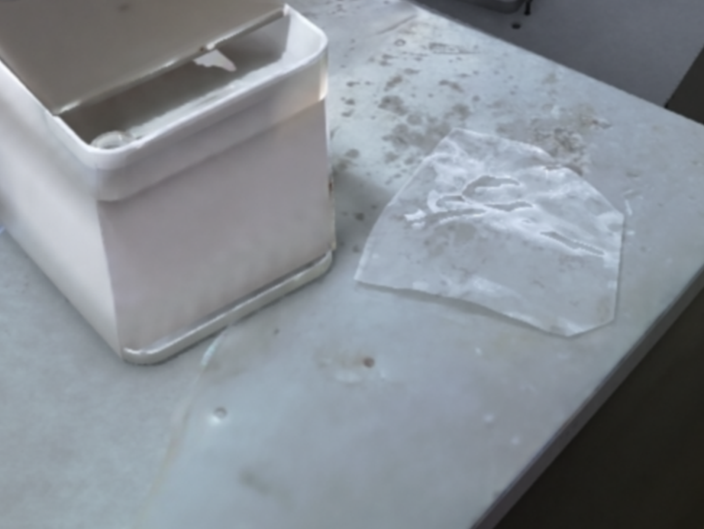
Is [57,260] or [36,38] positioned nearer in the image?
[36,38]

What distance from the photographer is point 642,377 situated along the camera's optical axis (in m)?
1.120

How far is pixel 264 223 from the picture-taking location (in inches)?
40.93

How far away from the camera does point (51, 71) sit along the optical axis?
95.6 cm

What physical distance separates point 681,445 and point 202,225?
1.370 ft

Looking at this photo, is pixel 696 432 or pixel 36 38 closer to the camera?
pixel 36 38

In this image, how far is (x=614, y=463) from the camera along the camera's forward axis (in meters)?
1.149

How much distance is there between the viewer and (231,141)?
38.19 inches

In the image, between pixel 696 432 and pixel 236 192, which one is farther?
pixel 696 432

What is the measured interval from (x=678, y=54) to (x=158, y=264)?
910mm

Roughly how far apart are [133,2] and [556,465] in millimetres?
359

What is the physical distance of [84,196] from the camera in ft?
3.145

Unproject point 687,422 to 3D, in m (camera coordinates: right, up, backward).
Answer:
(0.226, -0.107, -1.238)

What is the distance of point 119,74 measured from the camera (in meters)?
0.954

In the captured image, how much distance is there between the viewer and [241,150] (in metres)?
0.994

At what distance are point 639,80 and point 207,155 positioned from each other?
2.867ft

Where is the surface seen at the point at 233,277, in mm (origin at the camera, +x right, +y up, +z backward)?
(-68, -7, -1049)
